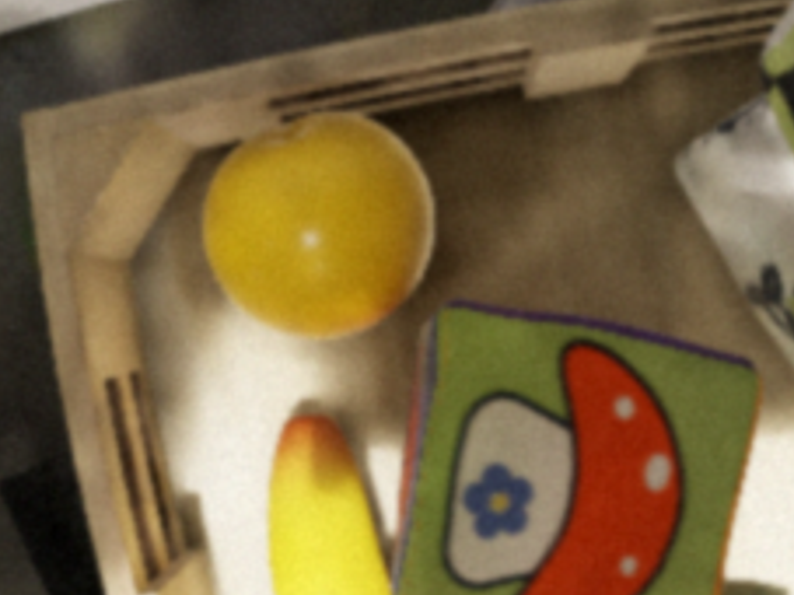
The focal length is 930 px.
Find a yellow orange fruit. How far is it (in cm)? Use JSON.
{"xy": [271, 218], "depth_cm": 21.9}
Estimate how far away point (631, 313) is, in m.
0.271
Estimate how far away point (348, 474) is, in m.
0.249
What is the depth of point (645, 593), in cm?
18.6
